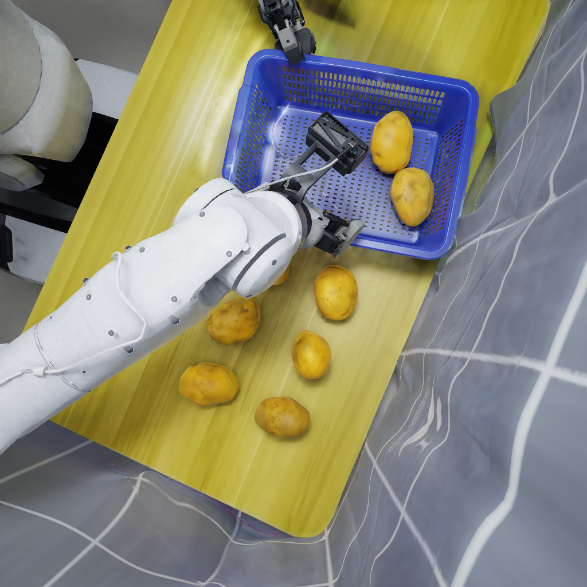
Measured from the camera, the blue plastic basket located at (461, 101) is 71.7cm away.
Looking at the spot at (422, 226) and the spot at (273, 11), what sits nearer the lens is the spot at (273, 11).
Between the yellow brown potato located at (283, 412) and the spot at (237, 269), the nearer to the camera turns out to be the spot at (237, 269).
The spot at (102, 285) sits 42.7cm from the camera.
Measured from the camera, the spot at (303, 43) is 72.2cm away.
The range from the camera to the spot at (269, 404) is 74.6cm.
